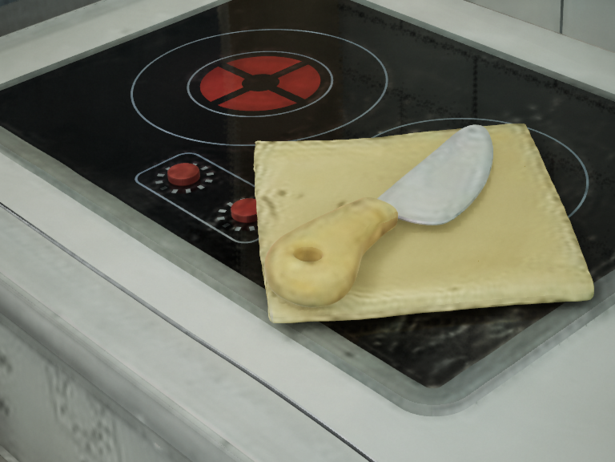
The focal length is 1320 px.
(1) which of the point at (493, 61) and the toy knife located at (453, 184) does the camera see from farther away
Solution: point at (493, 61)
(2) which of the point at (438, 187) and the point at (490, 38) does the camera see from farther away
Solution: point at (490, 38)
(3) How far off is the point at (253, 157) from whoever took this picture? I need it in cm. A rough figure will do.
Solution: 50
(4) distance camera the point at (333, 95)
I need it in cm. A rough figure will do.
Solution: 54
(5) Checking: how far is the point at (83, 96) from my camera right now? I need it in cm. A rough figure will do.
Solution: 55
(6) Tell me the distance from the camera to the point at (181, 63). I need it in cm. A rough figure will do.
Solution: 57
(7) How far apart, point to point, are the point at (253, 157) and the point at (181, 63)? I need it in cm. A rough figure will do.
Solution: 9
